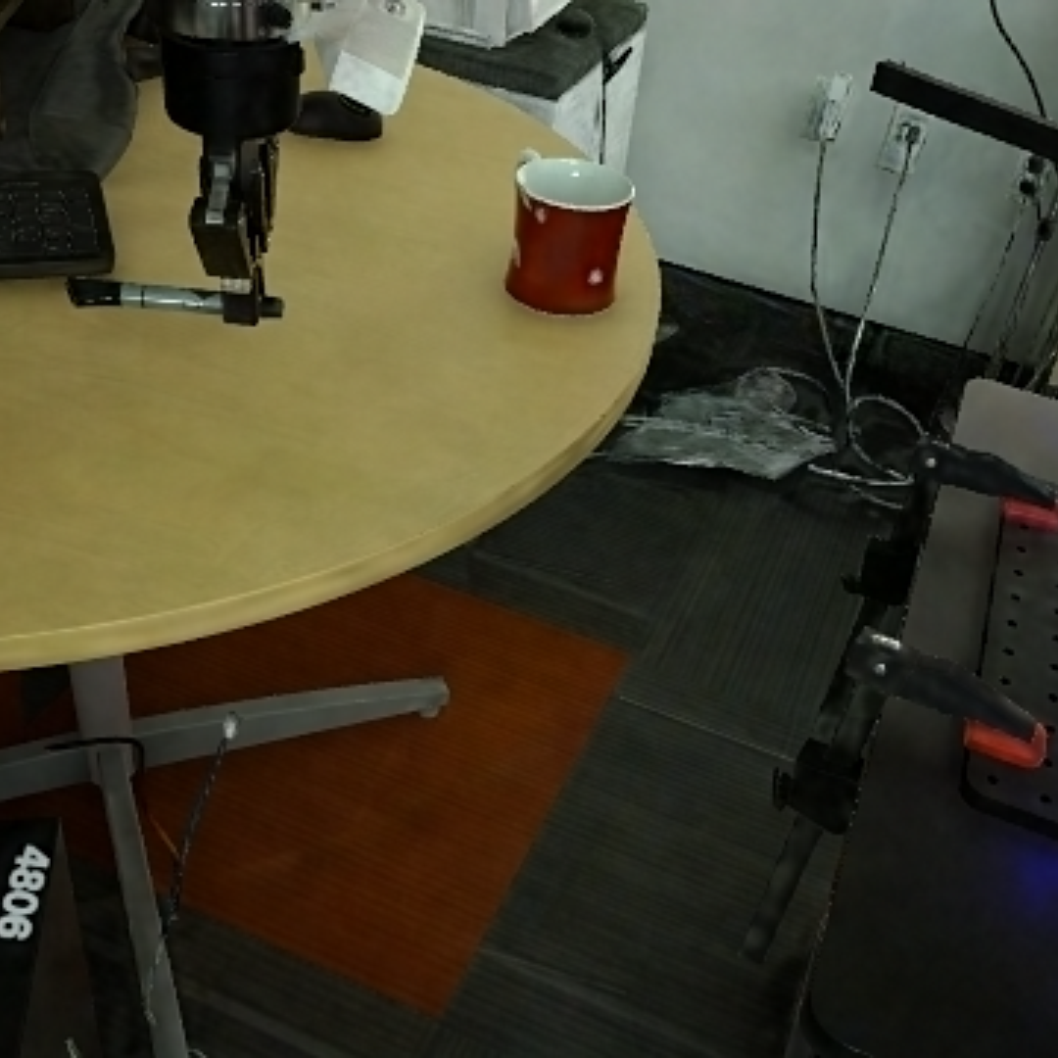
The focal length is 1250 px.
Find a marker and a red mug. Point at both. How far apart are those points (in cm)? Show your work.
Marker: at (207, 304), depth ≈ 77.3 cm
Red mug: at (562, 254), depth ≈ 94.1 cm
Offset across the image ≈ 23.3 cm
Depth offset = 94.1 − 77.3 = 16.8 cm
Distance = √(offset across the image² + depth offset²) = √(23.3² + 16.8²) = 28.7 cm
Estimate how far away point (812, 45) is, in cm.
218.6
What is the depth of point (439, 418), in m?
0.841
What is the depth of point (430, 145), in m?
1.209
